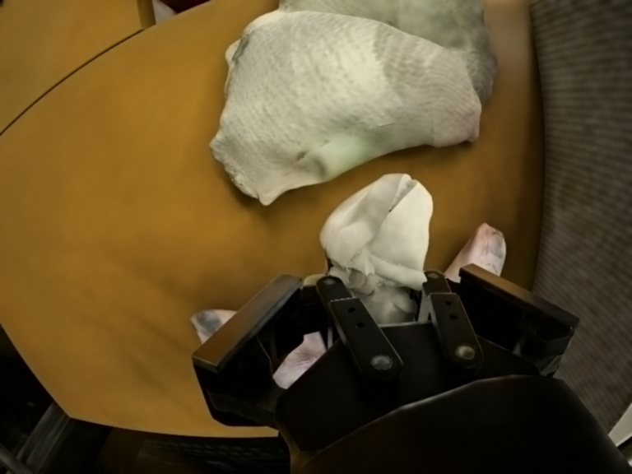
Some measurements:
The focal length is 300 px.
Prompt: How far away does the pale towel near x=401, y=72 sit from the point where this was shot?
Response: Close to 13.3 cm.

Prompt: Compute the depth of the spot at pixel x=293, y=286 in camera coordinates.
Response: About 12.0 cm.

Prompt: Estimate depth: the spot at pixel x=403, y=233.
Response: I'd say 12.8 cm.

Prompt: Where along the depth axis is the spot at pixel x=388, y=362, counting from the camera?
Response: That's 7.5 cm.

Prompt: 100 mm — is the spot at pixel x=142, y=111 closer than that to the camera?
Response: no

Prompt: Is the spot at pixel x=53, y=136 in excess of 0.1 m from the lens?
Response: yes

